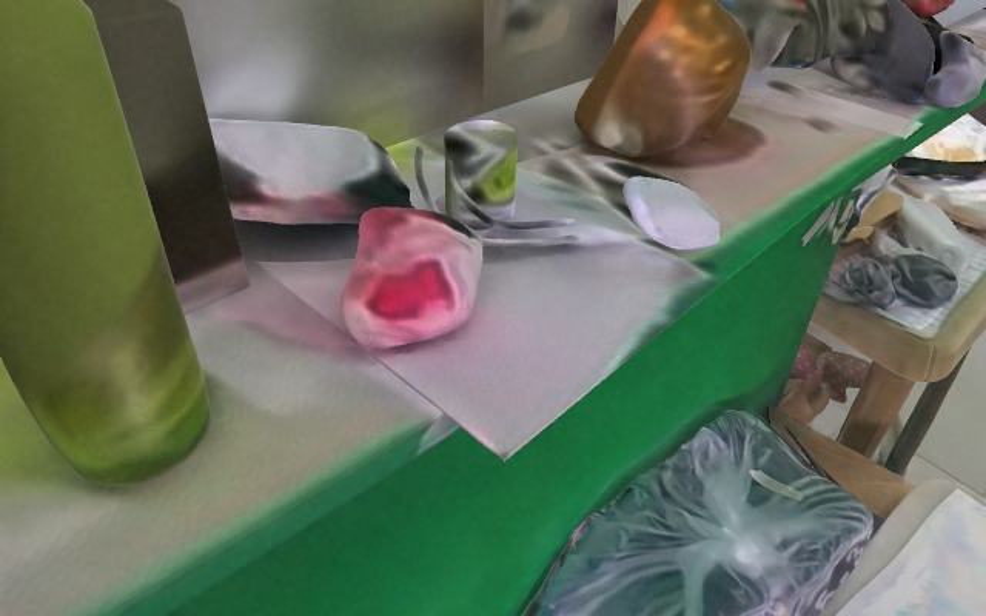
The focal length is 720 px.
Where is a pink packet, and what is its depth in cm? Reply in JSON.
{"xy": [438, 268], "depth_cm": 35.5}
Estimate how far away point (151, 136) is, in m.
0.316
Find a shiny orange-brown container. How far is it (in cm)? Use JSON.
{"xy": [641, 87], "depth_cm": 48.9}
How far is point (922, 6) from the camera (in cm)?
62.3
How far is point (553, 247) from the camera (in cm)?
42.0
